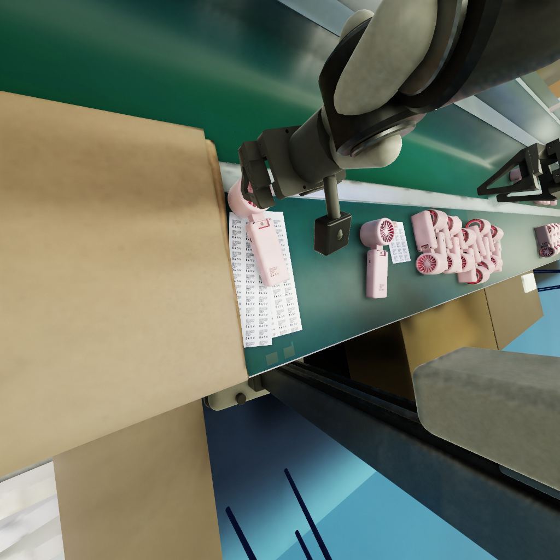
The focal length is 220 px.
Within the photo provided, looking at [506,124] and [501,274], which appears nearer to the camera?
[501,274]

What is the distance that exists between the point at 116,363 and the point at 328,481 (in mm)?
1571

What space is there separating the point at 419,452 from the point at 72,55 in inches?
30.34

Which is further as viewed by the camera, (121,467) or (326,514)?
(326,514)

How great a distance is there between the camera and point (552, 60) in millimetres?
91

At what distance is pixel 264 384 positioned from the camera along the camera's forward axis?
847mm

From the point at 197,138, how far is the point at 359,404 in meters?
0.571

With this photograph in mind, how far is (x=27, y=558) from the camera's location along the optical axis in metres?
0.271

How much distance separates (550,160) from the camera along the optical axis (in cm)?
34.9

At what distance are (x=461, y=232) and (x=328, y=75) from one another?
2.571 ft

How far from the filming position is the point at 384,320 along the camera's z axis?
20.80 inches

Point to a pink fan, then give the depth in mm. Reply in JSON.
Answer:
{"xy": [260, 226], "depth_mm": 351}

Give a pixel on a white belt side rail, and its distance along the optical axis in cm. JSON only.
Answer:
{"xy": [384, 193], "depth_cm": 59.3}

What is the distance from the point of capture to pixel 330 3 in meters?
0.605

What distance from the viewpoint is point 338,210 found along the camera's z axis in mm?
239

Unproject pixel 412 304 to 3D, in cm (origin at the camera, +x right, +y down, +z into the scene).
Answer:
(36.1, 6.8, 59.1)

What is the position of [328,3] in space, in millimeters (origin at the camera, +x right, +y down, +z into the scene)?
(136, -770, 601)

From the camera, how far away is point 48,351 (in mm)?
227

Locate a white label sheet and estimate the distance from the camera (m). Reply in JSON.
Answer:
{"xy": [399, 242], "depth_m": 0.597}

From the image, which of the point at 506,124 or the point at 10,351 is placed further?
the point at 506,124
